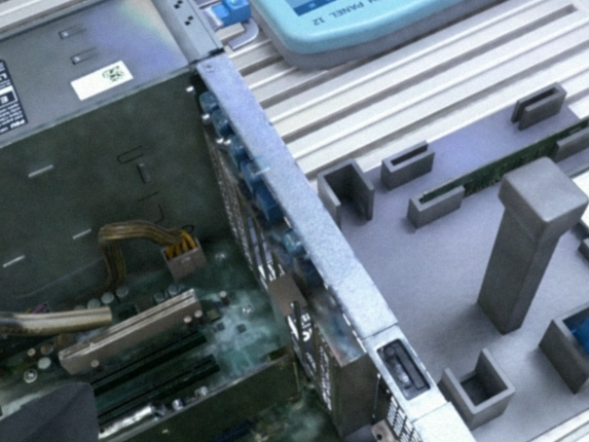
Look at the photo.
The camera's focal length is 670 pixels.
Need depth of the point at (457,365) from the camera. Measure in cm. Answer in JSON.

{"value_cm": 40.5}

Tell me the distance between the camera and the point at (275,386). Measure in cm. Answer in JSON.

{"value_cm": 34.5}

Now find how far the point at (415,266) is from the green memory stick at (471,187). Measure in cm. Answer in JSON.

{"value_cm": 6.8}

